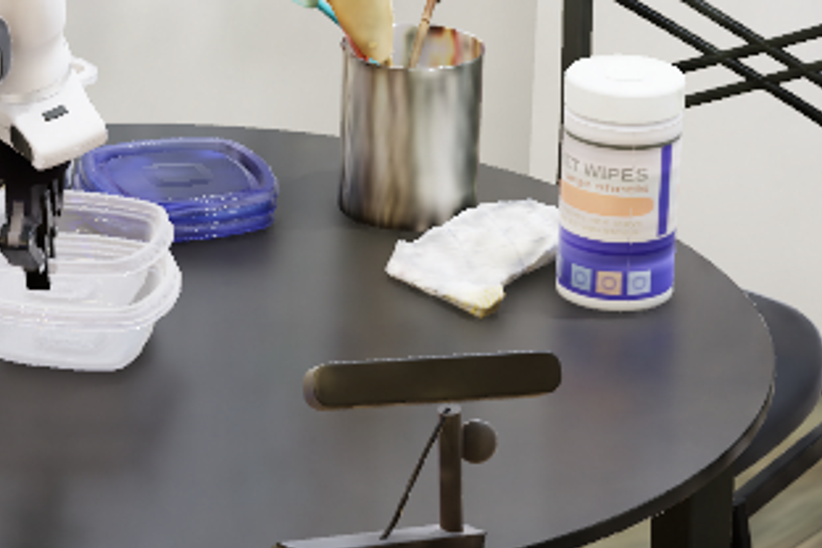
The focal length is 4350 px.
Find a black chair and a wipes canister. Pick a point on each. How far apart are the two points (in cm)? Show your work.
Black chair: at (791, 356), depth ≈ 450.6 cm
Wipes canister: at (609, 196), depth ≈ 384.6 cm
Offset in the image plane ≈ 21.9 cm
Depth offset = 450.6 - 384.6 = 66.0 cm
Straight-line distance = √(offset in the image plane² + depth offset²) = √(21.9² + 66.0²) = 69.5 cm
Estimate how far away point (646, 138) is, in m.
3.828
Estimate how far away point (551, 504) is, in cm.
350.6
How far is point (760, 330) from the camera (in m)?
3.870
